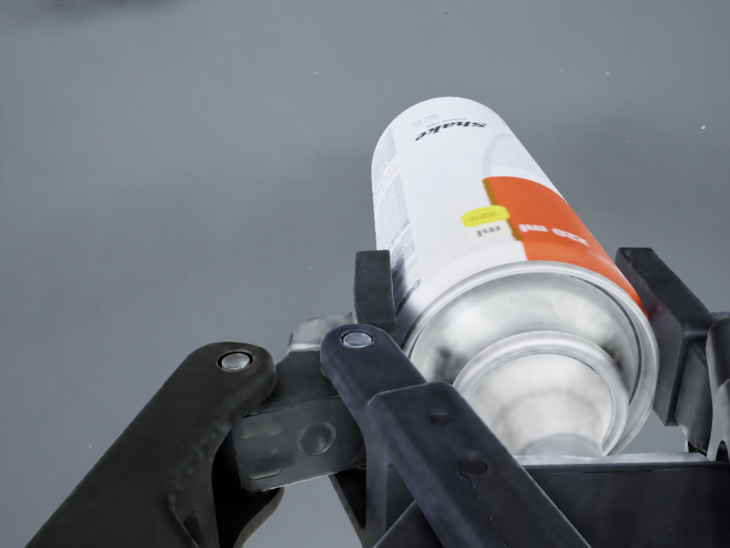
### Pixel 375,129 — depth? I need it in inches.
14.4 inches

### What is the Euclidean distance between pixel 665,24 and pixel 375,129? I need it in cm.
14.1 centimetres

